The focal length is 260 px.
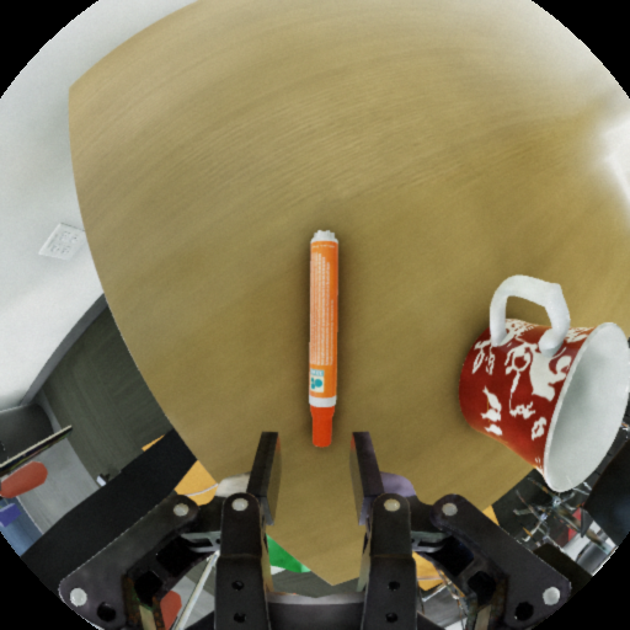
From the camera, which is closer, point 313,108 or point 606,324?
point 606,324

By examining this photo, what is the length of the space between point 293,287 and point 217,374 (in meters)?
0.078

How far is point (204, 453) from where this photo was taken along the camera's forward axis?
16.7 centimetres

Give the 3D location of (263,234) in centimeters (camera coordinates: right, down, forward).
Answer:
(-3.3, -5.3, 16.5)

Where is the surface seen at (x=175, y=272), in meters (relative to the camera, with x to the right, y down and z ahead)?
(-0.098, -0.030, 0.165)

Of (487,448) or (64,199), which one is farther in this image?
(64,199)

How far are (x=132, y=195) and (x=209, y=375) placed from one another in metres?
0.161

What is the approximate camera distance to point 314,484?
167 mm

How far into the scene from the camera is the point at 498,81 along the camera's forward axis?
16.0cm

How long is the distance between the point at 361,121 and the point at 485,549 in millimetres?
247

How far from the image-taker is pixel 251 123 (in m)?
0.164

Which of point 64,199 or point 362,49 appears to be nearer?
point 362,49

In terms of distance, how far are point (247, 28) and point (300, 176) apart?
9.27 inches

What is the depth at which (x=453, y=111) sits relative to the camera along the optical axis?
162 millimetres

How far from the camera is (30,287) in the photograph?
0.443 m

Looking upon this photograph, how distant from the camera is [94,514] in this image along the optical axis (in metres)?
0.179

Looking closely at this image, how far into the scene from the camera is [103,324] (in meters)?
0.906

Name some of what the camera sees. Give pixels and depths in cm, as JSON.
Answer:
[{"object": "red mug", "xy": [571, 394], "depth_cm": 11.9}, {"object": "orange marker", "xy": [319, 370], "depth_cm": 14.9}]
